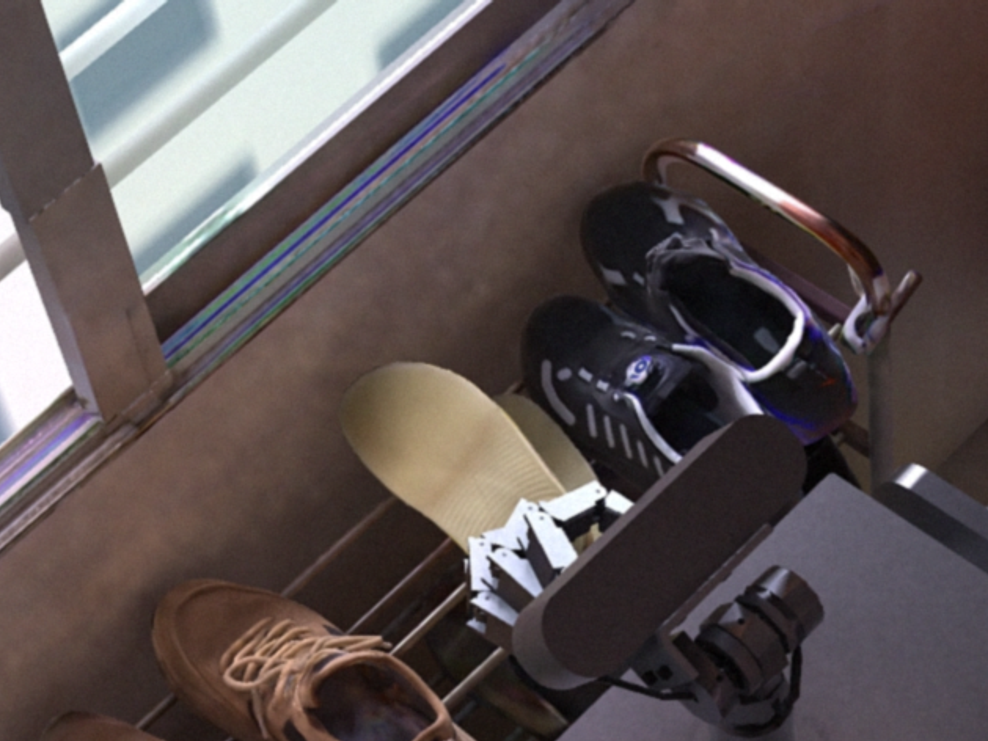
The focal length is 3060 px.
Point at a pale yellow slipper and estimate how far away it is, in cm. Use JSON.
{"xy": [465, 434], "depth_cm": 216.3}
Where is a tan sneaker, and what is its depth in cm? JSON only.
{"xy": [346, 689], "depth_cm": 219.3}
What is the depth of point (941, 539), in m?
1.561
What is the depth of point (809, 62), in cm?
252.4
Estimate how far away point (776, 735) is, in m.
1.389
